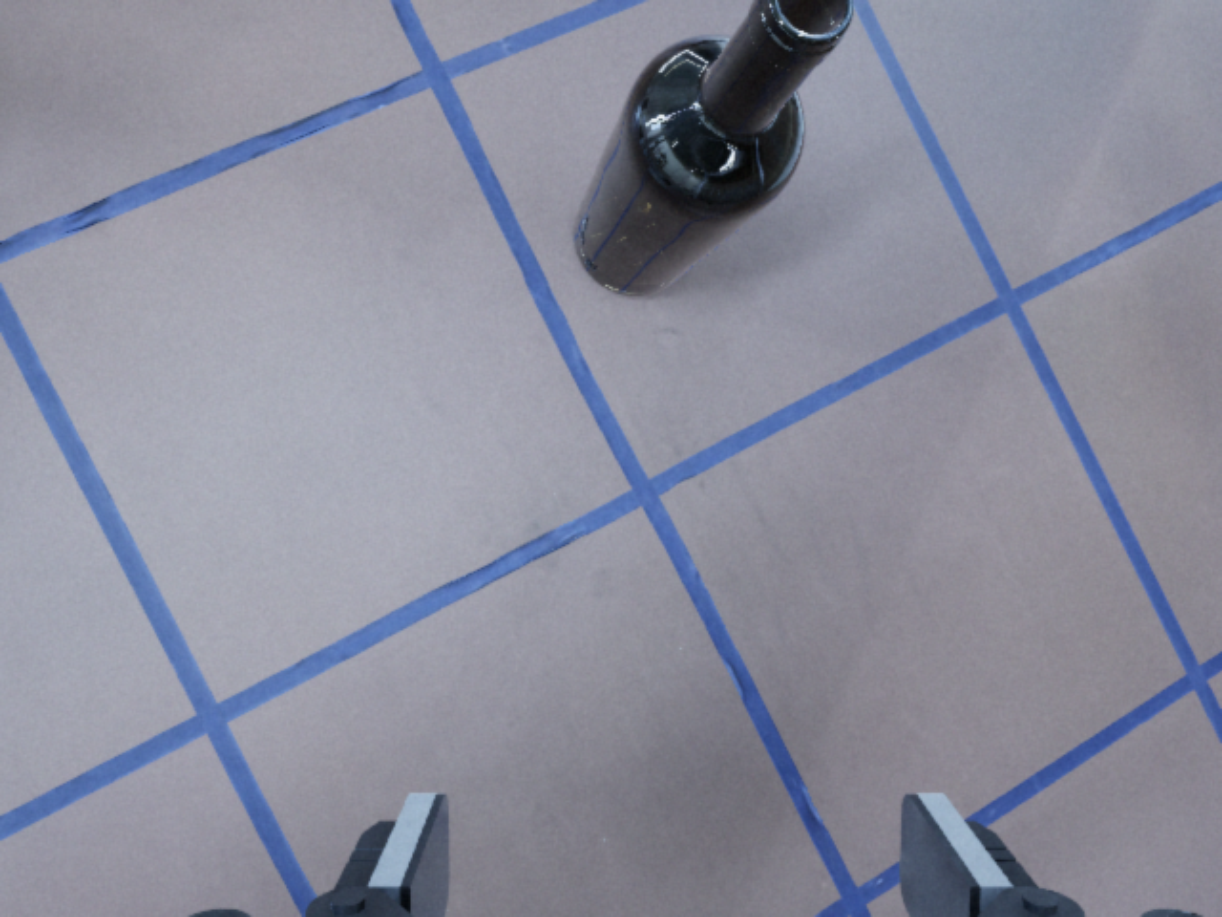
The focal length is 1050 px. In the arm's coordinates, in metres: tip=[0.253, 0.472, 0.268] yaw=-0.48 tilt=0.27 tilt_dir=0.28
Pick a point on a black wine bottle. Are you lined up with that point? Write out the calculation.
Black wine bottle: pixel (736, 115)
Where the gripper would land: (506, 652)
Error right in the picture ≈ 0.060 m
Error up in the picture ≈ 0.203 m
Picture right, in the arm's axes = (cos(yaw), sin(yaw)) = (cos(-0.48), sin(-0.48)) = (0.887, -0.462)
Picture up, in the arm's axes = (-sin(yaw), cos(yaw)) = (0.462, 0.887)
Move = error right · picture right + error up · picture up = 0.060 · (0.887, -0.462) + 0.203 · (0.462, 0.887) = (0.147, 0.152) m
New position = tip + move = (0.253, 0.472) + (0.147, 0.152) = (0.400, 0.624) m
Distance to move = √(0.147² + 0.152²) = 0.211 m
Lined up (within 0.02 m)? 0.211 ≥ 0.02, so no
